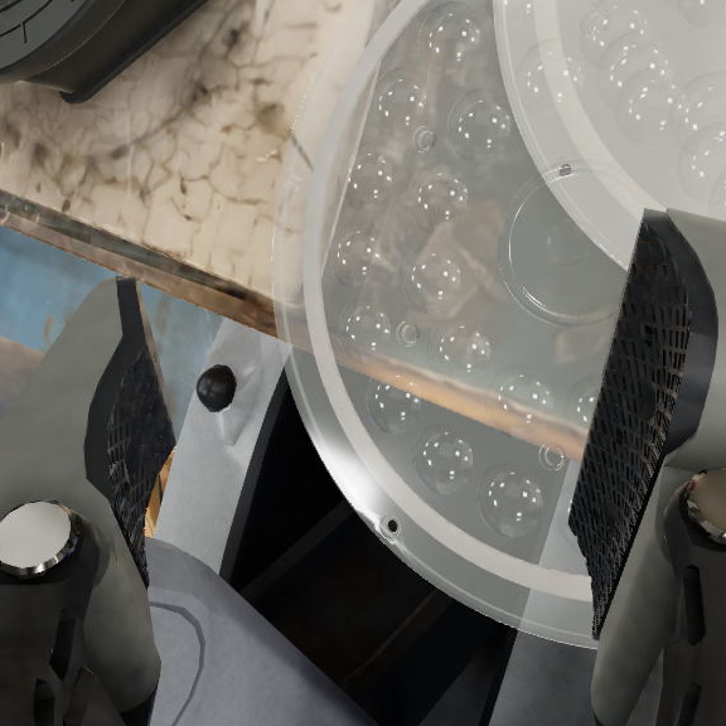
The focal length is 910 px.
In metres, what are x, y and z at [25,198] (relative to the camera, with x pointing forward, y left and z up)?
(0.362, 0.134, 0.065)

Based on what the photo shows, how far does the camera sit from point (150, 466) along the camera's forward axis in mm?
119

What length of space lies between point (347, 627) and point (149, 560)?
0.405 m

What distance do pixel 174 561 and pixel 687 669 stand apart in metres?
0.408

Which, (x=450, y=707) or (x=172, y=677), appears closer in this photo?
(x=172, y=677)

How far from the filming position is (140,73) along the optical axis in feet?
1.053

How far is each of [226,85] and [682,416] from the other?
244 millimetres

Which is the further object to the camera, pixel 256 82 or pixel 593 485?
pixel 256 82

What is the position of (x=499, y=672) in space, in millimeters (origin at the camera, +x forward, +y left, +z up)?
(730, -111, -250)

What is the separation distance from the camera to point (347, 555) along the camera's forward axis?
869mm

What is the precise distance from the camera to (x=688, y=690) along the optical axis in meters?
0.069

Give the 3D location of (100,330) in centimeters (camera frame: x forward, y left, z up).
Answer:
(11.1, 3.2, 0.4)

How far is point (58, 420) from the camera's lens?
0.336 ft

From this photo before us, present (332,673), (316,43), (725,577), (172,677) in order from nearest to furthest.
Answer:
(725,577) < (316,43) < (172,677) < (332,673)

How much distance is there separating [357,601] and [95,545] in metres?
0.769

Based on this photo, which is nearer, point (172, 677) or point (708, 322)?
point (708, 322)

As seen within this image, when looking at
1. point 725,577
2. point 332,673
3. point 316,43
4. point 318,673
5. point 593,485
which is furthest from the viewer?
point 332,673

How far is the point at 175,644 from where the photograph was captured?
45.2cm

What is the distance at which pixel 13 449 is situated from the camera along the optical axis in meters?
0.100

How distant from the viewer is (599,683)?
10.5 cm

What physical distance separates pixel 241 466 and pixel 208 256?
0.611 metres

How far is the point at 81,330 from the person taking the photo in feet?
0.366

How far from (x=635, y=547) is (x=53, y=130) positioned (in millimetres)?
316
